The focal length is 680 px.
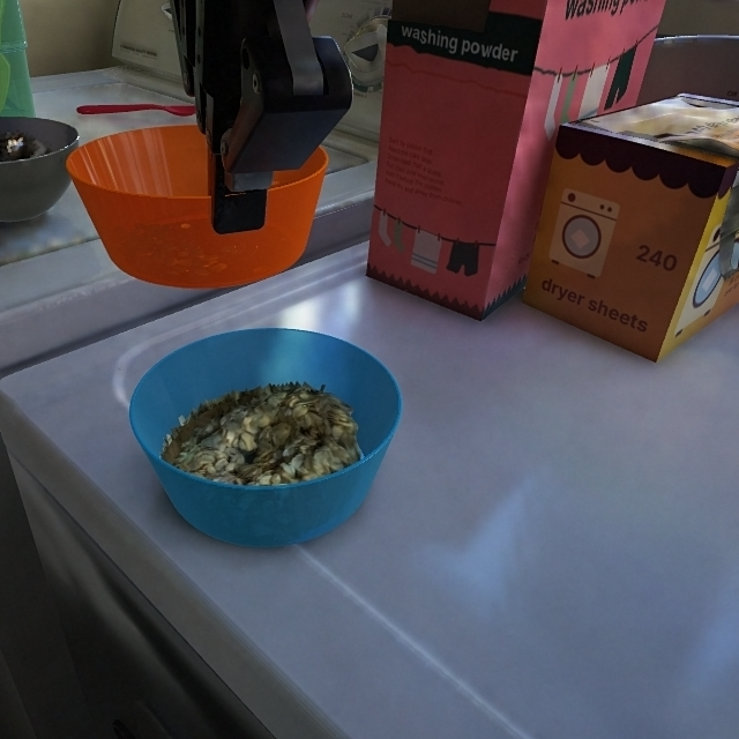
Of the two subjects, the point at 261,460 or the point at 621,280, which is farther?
the point at 621,280

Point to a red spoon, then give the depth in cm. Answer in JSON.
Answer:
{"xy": [185, 110], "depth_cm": 87.3}

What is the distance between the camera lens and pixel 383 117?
0.451 metres

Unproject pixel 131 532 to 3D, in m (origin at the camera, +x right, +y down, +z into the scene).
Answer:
(-0.103, 0.071, 0.296)

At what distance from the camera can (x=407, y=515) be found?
315 mm

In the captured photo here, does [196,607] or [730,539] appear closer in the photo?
[196,607]

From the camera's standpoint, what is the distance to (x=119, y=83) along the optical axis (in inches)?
40.44

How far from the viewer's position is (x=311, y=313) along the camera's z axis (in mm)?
467

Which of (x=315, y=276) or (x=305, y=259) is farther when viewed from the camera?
(x=305, y=259)

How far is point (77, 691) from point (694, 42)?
79.9 centimetres

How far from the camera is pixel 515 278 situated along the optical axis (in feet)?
1.622

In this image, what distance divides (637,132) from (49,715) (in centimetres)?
67.3

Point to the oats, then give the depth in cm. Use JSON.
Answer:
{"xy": [273, 400], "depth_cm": 35.6}

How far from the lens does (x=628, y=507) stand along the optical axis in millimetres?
328

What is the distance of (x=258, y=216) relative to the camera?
0.922 feet

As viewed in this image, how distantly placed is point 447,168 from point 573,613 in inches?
11.04

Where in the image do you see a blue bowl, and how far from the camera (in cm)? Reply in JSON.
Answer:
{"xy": [253, 527], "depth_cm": 27.6}

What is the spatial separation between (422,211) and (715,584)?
28.5cm

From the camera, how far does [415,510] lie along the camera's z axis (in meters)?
0.318

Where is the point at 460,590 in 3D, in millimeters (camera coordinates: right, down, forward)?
(37, 91, 281)
